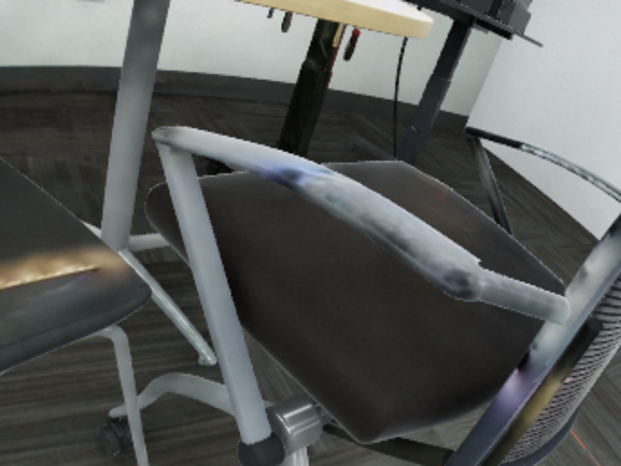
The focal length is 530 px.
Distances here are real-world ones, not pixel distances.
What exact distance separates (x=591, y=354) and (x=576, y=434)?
1.091 m

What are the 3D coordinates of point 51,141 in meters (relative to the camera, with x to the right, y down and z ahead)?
(-0.873, -0.338, 1.646)

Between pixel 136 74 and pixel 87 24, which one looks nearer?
pixel 136 74

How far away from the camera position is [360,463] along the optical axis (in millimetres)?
947

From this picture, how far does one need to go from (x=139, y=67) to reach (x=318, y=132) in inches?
63.79

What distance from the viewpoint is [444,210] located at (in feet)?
2.393

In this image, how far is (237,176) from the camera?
625 mm

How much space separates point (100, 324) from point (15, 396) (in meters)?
0.582

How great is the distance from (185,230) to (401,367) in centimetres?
21.0

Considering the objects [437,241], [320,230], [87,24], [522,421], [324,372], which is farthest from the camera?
[87,24]

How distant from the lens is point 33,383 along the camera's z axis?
0.849m

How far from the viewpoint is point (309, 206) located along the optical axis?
601mm

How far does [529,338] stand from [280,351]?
0.934 feet

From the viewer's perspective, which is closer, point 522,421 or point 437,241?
point 437,241

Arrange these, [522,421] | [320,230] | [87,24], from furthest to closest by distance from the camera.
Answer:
[87,24]
[320,230]
[522,421]

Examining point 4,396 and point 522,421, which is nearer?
point 522,421

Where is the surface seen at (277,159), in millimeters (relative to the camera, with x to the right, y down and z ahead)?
(-22, -49, 348)

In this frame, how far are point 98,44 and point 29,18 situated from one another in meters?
0.321

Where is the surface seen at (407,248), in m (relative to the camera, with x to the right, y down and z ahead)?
(0.051, 0.007, 0.277)

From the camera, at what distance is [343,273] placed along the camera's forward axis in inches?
19.90

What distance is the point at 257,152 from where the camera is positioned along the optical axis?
36.0 cm

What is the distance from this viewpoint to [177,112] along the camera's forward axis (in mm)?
2161

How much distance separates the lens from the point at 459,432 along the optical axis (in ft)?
3.619
